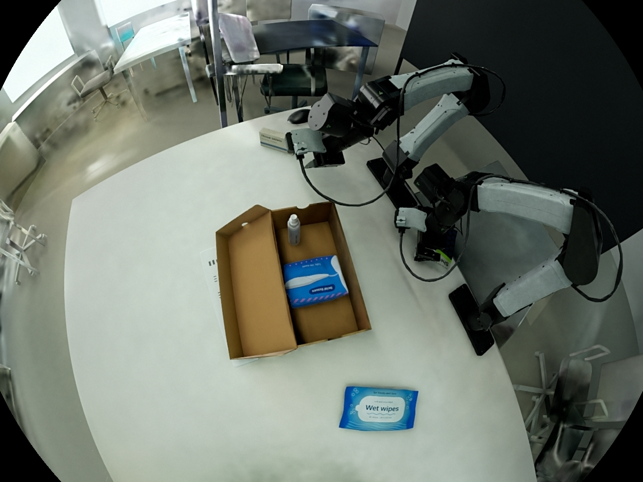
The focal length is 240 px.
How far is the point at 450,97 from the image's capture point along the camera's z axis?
0.439 meters

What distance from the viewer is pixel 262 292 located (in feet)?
1.592

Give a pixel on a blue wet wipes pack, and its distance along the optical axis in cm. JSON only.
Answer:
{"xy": [372, 415], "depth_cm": 42.2}

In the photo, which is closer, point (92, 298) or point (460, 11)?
point (92, 298)

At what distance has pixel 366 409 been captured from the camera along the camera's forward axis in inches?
16.91

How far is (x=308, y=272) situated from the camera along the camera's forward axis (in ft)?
1.746

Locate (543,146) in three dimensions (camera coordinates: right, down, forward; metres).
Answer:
(0.984, -0.417, 0.705)

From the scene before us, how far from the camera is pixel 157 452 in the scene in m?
0.333

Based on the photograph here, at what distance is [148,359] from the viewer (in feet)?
1.434

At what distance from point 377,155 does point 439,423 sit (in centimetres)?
81.2

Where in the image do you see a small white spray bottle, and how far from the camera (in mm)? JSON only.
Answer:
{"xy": [294, 231], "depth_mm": 532}

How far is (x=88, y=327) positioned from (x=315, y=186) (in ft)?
2.601

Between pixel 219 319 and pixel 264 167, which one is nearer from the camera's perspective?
pixel 219 319

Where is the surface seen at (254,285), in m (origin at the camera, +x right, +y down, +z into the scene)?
(-0.143, 0.095, 0.502)

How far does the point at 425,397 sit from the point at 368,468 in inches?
8.57

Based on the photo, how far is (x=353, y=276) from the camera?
0.492 meters

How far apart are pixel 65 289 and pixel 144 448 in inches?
21.06

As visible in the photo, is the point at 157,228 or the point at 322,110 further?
the point at 157,228

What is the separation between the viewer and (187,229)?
592 millimetres
